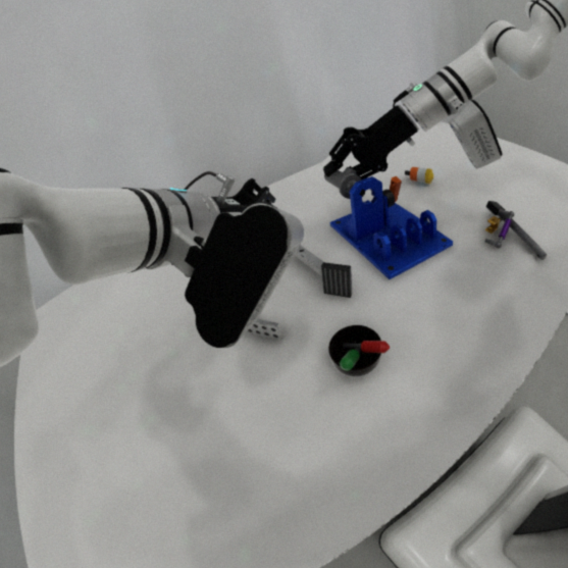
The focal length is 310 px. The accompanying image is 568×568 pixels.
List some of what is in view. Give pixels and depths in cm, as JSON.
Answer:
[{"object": "brake pedal", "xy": [336, 276], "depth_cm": 35.0}, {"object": "throttle pedal", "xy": [274, 329], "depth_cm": 33.0}]

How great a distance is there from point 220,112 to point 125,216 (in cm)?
47.1

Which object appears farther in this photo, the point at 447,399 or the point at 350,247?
the point at 350,247

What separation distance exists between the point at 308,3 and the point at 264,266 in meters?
0.649

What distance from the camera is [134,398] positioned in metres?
0.321

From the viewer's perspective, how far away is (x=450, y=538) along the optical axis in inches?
16.39

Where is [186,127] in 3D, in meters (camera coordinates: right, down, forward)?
(-0.186, -0.290, 0.511)

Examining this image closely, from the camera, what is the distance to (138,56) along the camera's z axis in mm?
390

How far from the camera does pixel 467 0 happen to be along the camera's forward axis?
1.715 ft

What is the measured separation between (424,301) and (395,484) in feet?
0.673

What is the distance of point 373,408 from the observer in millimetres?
260

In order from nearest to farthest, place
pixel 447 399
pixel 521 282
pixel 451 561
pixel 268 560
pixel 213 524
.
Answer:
pixel 268 560 < pixel 213 524 < pixel 447 399 < pixel 521 282 < pixel 451 561

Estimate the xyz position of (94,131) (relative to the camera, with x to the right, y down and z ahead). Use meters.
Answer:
(-0.332, -0.261, 0.423)

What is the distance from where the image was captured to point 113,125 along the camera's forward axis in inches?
17.23

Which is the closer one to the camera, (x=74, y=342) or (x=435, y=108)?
(x=435, y=108)

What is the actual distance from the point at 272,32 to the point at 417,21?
467 mm

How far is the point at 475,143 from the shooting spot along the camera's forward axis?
0.280 m

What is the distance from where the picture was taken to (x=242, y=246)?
174 millimetres
